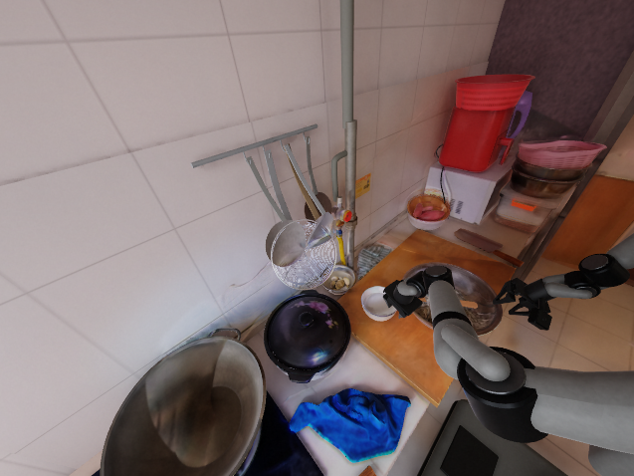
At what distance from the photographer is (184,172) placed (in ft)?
1.65

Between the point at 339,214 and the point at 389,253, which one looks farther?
the point at 389,253

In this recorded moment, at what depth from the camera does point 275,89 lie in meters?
0.57

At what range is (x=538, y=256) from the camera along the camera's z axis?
1.53 meters

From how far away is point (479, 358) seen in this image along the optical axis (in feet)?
0.97

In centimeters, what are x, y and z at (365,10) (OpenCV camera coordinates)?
(13.5, -62.8, 64.6)

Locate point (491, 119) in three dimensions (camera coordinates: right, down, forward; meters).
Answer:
(0.770, -0.520, 1.031)

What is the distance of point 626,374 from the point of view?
0.767 feet

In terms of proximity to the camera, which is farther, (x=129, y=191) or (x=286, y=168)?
(x=286, y=168)

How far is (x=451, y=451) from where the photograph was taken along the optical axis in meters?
0.97

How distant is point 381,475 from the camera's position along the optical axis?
55.7 cm

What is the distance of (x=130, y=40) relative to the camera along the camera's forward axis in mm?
378

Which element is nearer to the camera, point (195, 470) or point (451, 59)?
point (195, 470)

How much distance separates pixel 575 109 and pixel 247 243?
1691 millimetres

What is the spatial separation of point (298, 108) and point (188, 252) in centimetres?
47.1

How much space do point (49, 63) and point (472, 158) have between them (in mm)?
1410

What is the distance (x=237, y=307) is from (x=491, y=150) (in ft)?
4.30
